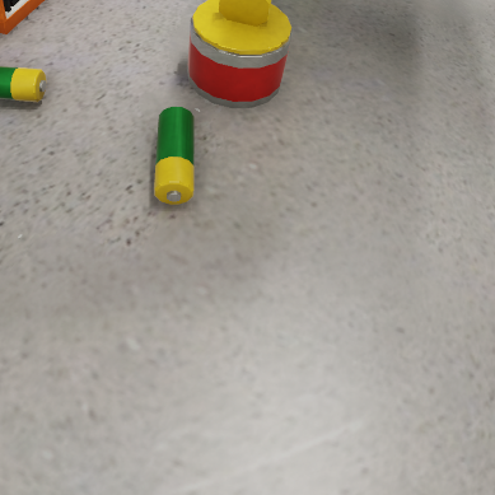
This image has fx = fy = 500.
measured depth of the battery @ x=171, y=138 (cm)	22
